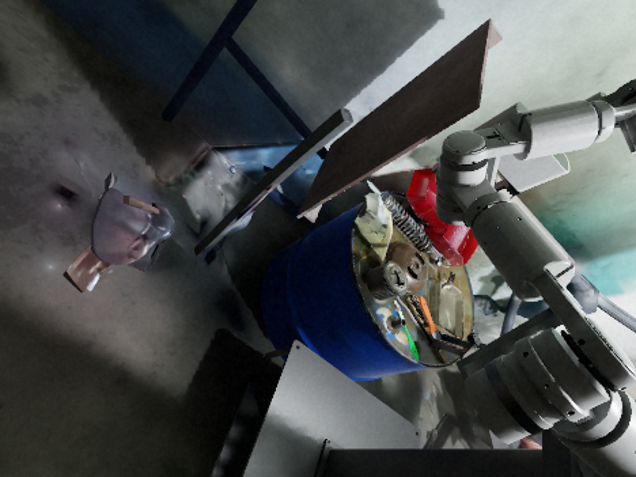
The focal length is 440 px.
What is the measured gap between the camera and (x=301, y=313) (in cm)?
138.0

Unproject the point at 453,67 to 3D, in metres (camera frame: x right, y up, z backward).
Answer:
(0.291, 0.373, -1.006)

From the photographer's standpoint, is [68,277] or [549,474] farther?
[68,277]

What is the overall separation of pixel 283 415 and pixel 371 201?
646 mm

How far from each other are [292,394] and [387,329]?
317mm

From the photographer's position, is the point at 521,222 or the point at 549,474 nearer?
the point at 521,222

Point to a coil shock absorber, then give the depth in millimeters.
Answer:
(416, 238), 1427 millimeters

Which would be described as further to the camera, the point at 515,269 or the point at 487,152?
the point at 487,152

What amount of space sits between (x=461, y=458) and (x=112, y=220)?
97.6 centimetres

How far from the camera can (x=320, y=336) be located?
4.424 ft

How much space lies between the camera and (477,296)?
178.9cm

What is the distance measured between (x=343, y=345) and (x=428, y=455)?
0.434 meters

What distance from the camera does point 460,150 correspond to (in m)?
0.666

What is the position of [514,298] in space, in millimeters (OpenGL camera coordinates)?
(710, -223, -1657)

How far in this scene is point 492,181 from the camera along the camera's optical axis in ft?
2.375

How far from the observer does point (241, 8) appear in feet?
3.917

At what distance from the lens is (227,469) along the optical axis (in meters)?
1.124

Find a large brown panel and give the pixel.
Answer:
[460, 71]

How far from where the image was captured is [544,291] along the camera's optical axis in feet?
1.721
